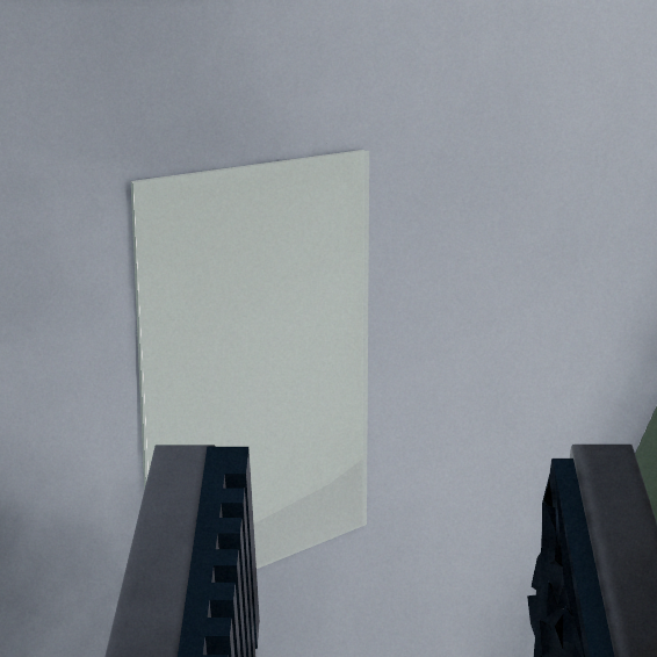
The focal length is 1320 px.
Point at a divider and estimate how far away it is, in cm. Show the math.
Location: (233, 291)
Opposite edges: (249, 164), (266, 564)
Size in the image = sqrt((266 - 249)^2 + (564 - 164)^2) = 400 px
Physical size ≈ 6.1 cm
Distance = focal length * physical size / size in the image = 1320 * 6.1 / 400 = 20.1 cm
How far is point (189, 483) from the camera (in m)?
0.12
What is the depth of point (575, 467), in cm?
12.5
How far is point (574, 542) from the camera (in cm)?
11.6
